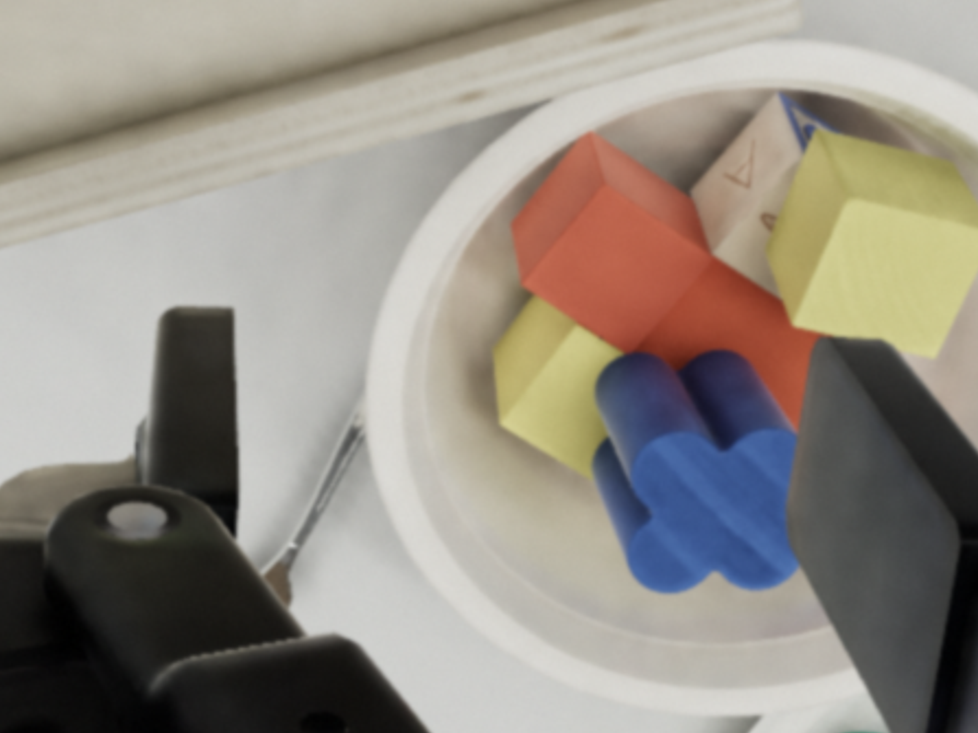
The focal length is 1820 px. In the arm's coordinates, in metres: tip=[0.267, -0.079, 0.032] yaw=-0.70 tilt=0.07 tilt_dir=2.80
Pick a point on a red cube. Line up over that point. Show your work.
Red cube: at (602, 246)
Going straight down, the gripper lands at: (458, 81)
Offset right in the picture ≈ 0.042 m
Offset up in the picture ≈ -0.067 m
Picture right, in the arm's axes = (cos(yaw), sin(yaw)) = (cos(-0.70), sin(-0.70)) = (0.765, -0.644)
Picture up, in the arm's axes = (-sin(yaw), cos(yaw)) = (0.644, 0.765)
Move = offset right * picture right + offset up * picture up = 0.042 * (0.765, -0.644) + (-0.067) * (0.644, 0.765) = (-0.011, -0.078) m
Goal = tip + move = (0.267, -0.079) + (-0.011, -0.078) = (0.256, -0.157) m
Length of the move = sqrt((-0.011)^2 + (-0.078)^2) = 0.079 m
Lined up before moving (within 0.02 m)? 0.079 >= 0.02, so no
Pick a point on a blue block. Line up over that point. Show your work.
Blue block: at (690, 432)
Going straight down, the gripper lands at: (458, 81)
Offset right in the picture ≈ 0.057 m
Offset up in the picture ≈ -0.089 m
Picture right, in the arm's axes = (cos(yaw), sin(yaw)) = (cos(-0.70), sin(-0.70)) = (0.765, -0.644)
Picture up, in the arm's axes = (-sin(yaw), cos(yaw)) = (0.644, 0.765)
Move = offset right * picture right + offset up * picture up = 0.057 * (0.765, -0.644) + (-0.089) * (0.644, 0.765) = (-0.014, -0.105) m
Goal = tip + move = (0.267, -0.079) + (-0.014, -0.105) = (0.253, -0.184) m
Length of the move = sqrt((-0.014)^2 + (-0.105)^2) = 0.106 m
Lined up before moving (within 0.02 m)? 0.106 >= 0.02, so no
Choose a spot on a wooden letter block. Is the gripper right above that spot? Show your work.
Wooden letter block: at (725, 208)
Going straight down, the gripper lands at: (458, 81)
Offset right in the picture ≈ 0.068 m
Offset up in the picture ≈ -0.060 m
Picture right, in the arm's axes = (cos(yaw), sin(yaw)) = (cos(-0.70), sin(-0.70)) = (0.765, -0.644)
Picture up, in the arm's axes = (-sin(yaw), cos(yaw)) = (0.644, 0.765)
Move = offset right * picture right + offset up * picture up = 0.068 * (0.765, -0.644) + (-0.060) * (0.644, 0.765) = (0.013, -0.090) m
Goal = tip + move = (0.267, -0.079) + (0.013, -0.090) = (0.280, -0.169) m
Length of the move = sqrt(0.013^2 + (-0.090)^2) = 0.091 m
Lined up (within 0.02 m)? 0.091 >= 0.02, so no
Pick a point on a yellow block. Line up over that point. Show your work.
Yellow block: at (532, 364)
Going straight down, the gripper lands at: (458, 81)
Offset right in the picture ≈ 0.031 m
Offset up in the picture ≈ -0.098 m
Picture right, in the arm's axes = (cos(yaw), sin(yaw)) = (cos(-0.70), sin(-0.70)) = (0.765, -0.644)
Picture up, in the arm's axes = (-sin(yaw), cos(yaw)) = (0.644, 0.765)
Move = offset right * picture right + offset up * picture up = 0.031 * (0.765, -0.644) + (-0.098) * (0.644, 0.765) = (-0.039, -0.095) m
Goal = tip + move = (0.267, -0.079) + (-0.039, -0.095) = (0.228, -0.174) m
Length of the move = sqrt((-0.039)^2 + (-0.095)^2) = 0.103 m
Lined up before moving (within 0.02 m)? 0.103 >= 0.02, so no
